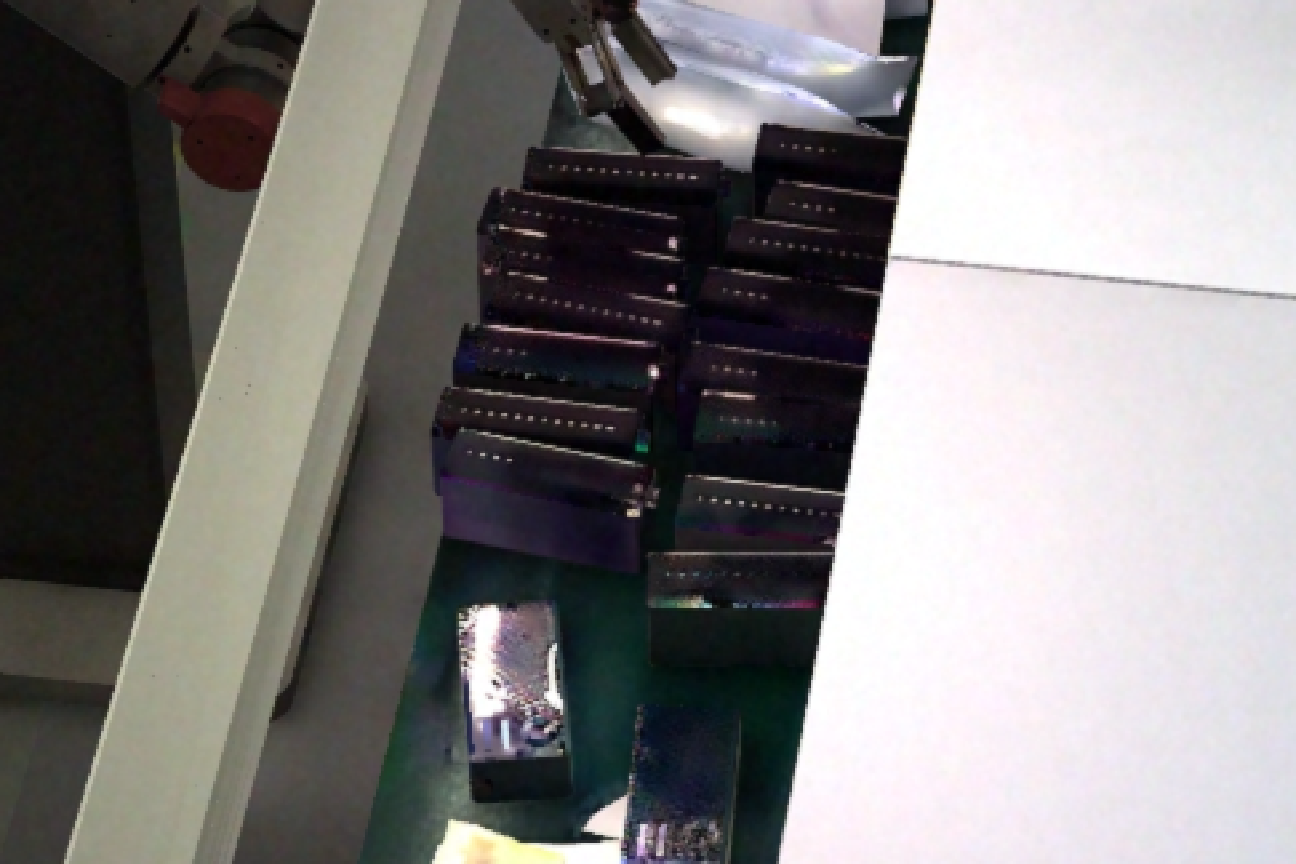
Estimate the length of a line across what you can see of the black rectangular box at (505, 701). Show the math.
True size ≈ 7.2 cm
Edges: (464, 705), (567, 697)
Size in pixels = sqrt((567 - 464)^2 + (705 - 697)^2) = 103 px
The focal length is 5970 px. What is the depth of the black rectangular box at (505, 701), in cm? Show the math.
Distance from the camera = focal length * true size / size in pixels = 5970 * 7.2 / 103 = 417.3 cm
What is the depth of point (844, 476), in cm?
434.7
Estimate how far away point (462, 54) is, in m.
5.870
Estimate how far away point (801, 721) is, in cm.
423.5
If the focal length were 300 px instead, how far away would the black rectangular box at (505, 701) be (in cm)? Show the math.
Distance from the camera = focal length * true size / size in pixels = 300 * 7.2 / 103 = 21.0 cm
